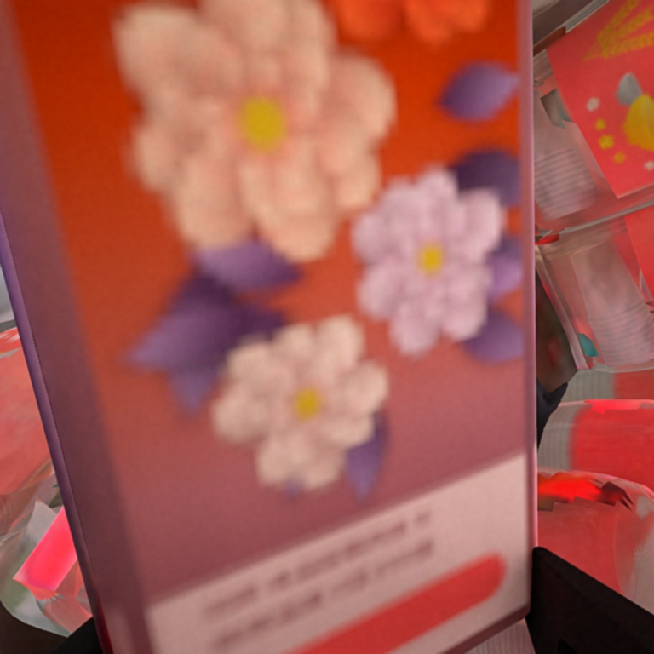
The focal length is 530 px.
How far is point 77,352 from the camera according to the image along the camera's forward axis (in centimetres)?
5.5

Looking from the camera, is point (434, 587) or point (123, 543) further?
point (434, 587)

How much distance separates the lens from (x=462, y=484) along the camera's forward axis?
0.083 metres

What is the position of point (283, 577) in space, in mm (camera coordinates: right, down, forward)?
(-6, 34, 71)

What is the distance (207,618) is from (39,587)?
0.527ft

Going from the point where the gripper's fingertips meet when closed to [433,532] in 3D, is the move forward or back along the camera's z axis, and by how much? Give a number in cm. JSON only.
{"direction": "back", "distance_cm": 1.7}

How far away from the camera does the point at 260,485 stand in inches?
2.65

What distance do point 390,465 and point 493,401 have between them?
0.020 m

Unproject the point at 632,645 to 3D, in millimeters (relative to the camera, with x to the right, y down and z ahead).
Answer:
(37, 39, 66)

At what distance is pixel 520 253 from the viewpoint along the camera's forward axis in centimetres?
8.0

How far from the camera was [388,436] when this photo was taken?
7.5cm

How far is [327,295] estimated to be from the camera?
67 millimetres

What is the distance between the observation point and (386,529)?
78 millimetres

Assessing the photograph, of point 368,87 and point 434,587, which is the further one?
point 434,587

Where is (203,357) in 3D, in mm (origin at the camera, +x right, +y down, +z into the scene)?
(-14, 3, 61)

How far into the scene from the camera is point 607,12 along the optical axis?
0.391 m

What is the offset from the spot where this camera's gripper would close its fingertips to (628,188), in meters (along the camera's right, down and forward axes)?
(0.231, -0.156, 0.318)

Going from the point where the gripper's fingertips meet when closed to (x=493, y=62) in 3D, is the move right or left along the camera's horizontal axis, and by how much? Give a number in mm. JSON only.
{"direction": "right", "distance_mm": 18}

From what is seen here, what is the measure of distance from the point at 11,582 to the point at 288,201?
0.355m

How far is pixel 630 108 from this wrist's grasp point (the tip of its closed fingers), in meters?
0.425

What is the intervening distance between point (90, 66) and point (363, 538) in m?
0.067

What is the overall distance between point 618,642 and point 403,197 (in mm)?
63

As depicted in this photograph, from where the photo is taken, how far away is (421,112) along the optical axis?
0.223 ft
